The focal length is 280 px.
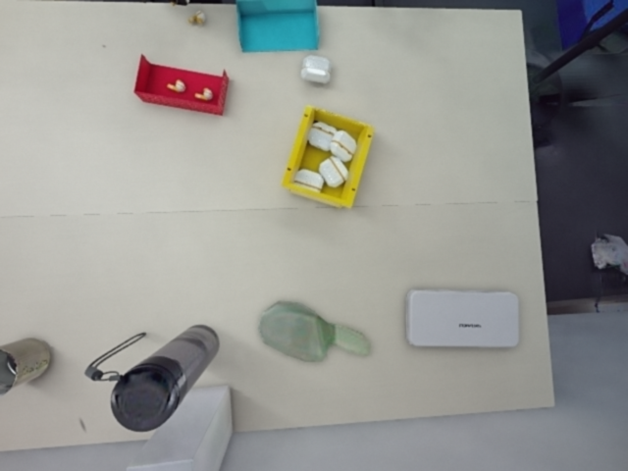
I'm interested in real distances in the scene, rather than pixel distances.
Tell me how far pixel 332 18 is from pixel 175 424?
29.50 inches

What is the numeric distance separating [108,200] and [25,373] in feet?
0.98

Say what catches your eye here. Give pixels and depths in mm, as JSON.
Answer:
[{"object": "white box", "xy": [500, 315], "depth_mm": 529}, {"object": "grey water bottle", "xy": [205, 347], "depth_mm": 440}, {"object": "red tray", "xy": [153, 82], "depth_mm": 528}]

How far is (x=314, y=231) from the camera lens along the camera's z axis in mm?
535

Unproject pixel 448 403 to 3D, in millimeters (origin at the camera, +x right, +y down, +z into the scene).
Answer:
(254, 316, 534)

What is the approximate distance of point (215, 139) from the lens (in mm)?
532

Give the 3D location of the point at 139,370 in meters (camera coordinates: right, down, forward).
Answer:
(-0.195, 0.151, 0.319)

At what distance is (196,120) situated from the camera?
1.745ft

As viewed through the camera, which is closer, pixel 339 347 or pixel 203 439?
pixel 203 439

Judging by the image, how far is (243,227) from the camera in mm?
527

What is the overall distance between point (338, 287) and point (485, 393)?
346 millimetres

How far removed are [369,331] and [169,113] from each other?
0.55 meters

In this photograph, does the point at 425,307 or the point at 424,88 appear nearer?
the point at 425,307

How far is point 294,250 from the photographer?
1.741 feet

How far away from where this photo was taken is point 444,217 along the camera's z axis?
0.55m

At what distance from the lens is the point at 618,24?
37.53 inches

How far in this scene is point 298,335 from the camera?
0.51 metres
